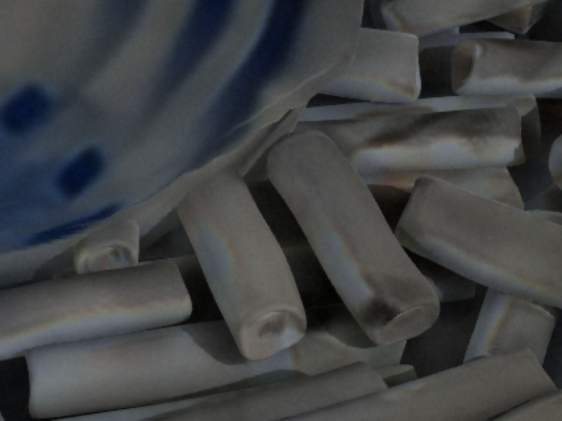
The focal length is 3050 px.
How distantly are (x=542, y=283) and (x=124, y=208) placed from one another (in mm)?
104

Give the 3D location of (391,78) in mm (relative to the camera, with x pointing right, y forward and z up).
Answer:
(29, 805, 35)

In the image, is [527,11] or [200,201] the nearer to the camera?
[200,201]

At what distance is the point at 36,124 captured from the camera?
74.3cm

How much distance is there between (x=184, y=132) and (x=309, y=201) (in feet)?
0.138

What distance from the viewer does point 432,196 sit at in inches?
30.24

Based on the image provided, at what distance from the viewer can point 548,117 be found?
2.734 feet

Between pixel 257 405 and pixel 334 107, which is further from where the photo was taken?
pixel 334 107

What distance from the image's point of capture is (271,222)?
2.584 feet

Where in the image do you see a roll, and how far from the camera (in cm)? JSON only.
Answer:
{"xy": [129, 290], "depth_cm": 75.3}

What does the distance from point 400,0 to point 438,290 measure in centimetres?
9.3

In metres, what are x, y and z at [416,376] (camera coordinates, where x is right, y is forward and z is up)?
(0.033, 0.743, -0.040)

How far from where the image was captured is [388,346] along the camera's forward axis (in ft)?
2.475

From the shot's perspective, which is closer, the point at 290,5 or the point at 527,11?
the point at 290,5

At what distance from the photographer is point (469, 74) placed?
81.4cm

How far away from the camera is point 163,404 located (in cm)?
73.8

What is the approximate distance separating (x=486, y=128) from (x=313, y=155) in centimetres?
4.8

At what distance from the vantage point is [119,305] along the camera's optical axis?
29.66 inches
